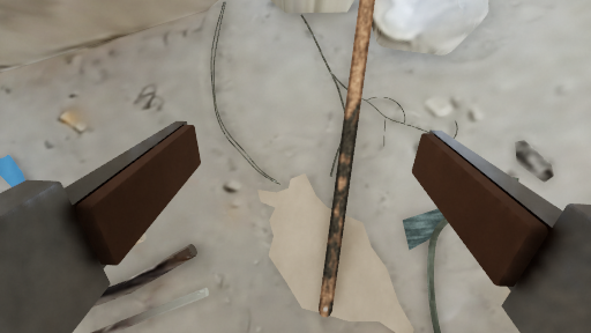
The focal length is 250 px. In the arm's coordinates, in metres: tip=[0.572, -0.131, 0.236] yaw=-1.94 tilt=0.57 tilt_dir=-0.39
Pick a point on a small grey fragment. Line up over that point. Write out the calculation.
Small grey fragment: at (526, 160)
Going straight down, the gripper lands at: (301, 172)
Error right in the picture ≈ 0.203 m
Error up in the picture ≈ 0.019 m
Picture right, in the arm's axes = (cos(yaw), sin(yaw)) = (cos(-1.94), sin(-1.94)) = (-0.361, -0.933)
Picture up, in the arm's axes = (-sin(yaw), cos(yaw)) = (0.933, -0.361)
Move = error right * picture right + error up * picture up = 0.203 * (-0.361, -0.933) + 0.019 * (0.933, -0.361) = (-0.056, -0.196) m
Goal = tip + move = (0.572, -0.131) + (-0.056, -0.196) = (0.516, -0.327) m
Length of the move = sqrt((-0.056)^2 + (-0.196)^2) = 0.204 m
Lined up to begin with (within 0.02 m)? 0.204 >= 0.02, so no
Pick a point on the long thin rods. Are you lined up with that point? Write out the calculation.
Long thin rods: at (121, 326)
Going straight down, the gripper lands at: (301, 172)
Error right in the picture ≈ -0.136 m
Error up in the picture ≈ -0.130 m
Picture right, in the arm's axes = (cos(yaw), sin(yaw)) = (cos(-1.94), sin(-1.94)) = (-0.361, -0.933)
Picture up, in the arm's axes = (-sin(yaw), cos(yaw)) = (0.933, -0.361)
Move = error right * picture right + error up * picture up = -0.136 * (-0.361, -0.933) + (-0.130) * (0.933, -0.361) = (-0.072, 0.174) m
Goal = tip + move = (0.572, -0.131) + (-0.072, 0.174) = (0.500, 0.043) m
Length of the move = sqrt((-0.072)^2 + 0.174^2) = 0.188 m
Lined up (within 0.02 m)? 0.188 >= 0.02, so no
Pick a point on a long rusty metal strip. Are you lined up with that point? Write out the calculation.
Long rusty metal strip: at (351, 121)
Going straight down, the gripper lands at: (301, 172)
Error right in the picture ≈ 0.039 m
Error up in the picture ≈ 0.041 m
Picture right, in the arm's axes = (cos(yaw), sin(yaw)) = (cos(-1.94), sin(-1.94)) = (-0.361, -0.933)
Picture up, in the arm's axes = (-sin(yaw), cos(yaw)) = (0.933, -0.361)
Move = error right * picture right + error up * picture up = 0.039 * (-0.361, -0.933) + 0.041 * (0.933, -0.361) = (0.024, -0.051) m
Goal = tip + move = (0.572, -0.131) + (0.024, -0.051) = (0.596, -0.182) m
Length of the move = sqrt(0.024^2 + (-0.051)^2) = 0.056 m
Lined up (within 0.02 m)? 0.056 >= 0.02, so no
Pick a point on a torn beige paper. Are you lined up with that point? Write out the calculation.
Torn beige paper: at (292, 234)
Going straight down, the gripper lands at: (301, 172)
Error right in the picture ≈ -0.005 m
Error up in the picture ≈ -0.056 m
Picture right, in the arm's axes = (cos(yaw), sin(yaw)) = (cos(-1.94), sin(-1.94)) = (-0.361, -0.933)
Picture up, in the arm's axes = (-sin(yaw), cos(yaw)) = (0.933, -0.361)
Move = error right * picture right + error up * picture up = -0.005 * (-0.361, -0.933) + (-0.056) * (0.933, -0.361) = (-0.050, 0.025) m
Goal = tip + move = (0.572, -0.131) + (-0.050, 0.025) = (0.522, -0.106) m
Length of the move = sqrt((-0.050)^2 + 0.025^2) = 0.056 m
Lined up (within 0.02 m)? 0.056 >= 0.02, so no
